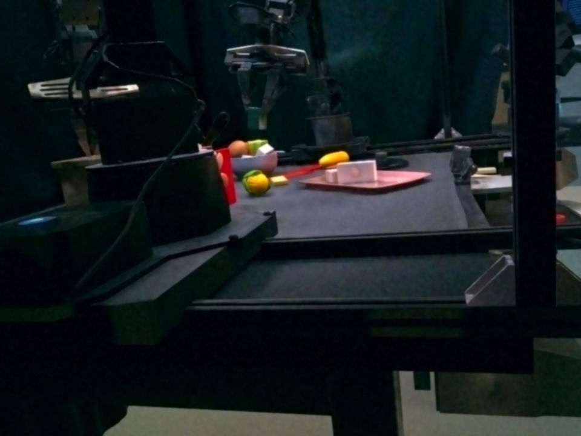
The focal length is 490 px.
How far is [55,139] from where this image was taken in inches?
38.59

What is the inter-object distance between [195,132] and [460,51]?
1.142 meters

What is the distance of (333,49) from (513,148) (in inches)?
53.70

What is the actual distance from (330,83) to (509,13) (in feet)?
3.543

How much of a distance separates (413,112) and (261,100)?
47.1 cm

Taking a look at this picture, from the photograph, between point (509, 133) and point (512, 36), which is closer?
point (512, 36)

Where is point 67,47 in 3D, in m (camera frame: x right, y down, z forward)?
(-0.312, -0.238, 0.694)

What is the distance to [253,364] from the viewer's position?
352 mm

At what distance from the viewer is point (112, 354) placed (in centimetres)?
38.3

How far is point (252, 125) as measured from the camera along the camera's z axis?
0.867 m

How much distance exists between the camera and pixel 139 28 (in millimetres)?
446

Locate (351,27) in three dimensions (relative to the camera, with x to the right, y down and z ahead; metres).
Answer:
(0.186, -0.577, 1.498)

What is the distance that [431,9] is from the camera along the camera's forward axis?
138.0cm

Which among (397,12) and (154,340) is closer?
(154,340)

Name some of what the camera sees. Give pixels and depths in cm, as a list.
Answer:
- white rectangular block (365, 172): 91.1 cm

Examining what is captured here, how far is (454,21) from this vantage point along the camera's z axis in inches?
54.30

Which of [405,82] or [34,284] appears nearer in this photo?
[34,284]

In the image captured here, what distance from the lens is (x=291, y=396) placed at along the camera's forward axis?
1.297 ft
